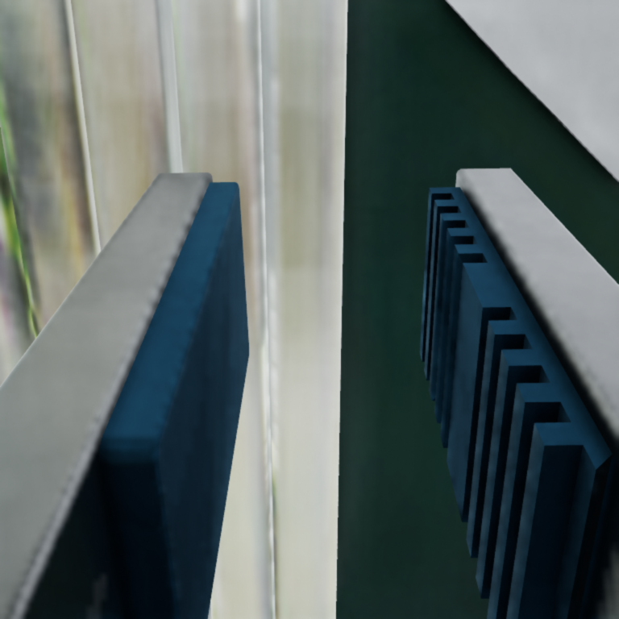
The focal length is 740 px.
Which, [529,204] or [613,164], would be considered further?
[613,164]

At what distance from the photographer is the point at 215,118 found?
0.10 meters

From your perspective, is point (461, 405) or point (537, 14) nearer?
point (461, 405)

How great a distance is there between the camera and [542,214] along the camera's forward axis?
66mm

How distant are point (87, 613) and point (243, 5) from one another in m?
0.08

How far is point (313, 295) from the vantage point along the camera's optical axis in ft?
0.37

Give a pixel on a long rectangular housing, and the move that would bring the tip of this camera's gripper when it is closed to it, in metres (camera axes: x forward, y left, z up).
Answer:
(309, 161), offset (0.021, 0.003, 0.017)

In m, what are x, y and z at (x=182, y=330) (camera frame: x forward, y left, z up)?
(0.049, 0.008, -0.001)

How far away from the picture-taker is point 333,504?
0.13 metres

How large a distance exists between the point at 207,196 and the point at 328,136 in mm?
35

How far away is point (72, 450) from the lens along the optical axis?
0.121ft

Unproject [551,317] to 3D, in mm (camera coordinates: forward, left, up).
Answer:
(49, -16, -1)

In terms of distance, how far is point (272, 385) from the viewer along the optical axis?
0.400 ft

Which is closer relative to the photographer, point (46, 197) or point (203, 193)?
point (203, 193)

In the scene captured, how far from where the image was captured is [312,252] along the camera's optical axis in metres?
0.11

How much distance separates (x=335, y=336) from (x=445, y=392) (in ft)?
0.16

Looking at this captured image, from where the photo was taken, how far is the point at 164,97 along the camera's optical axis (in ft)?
0.35

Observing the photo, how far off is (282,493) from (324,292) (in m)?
0.04
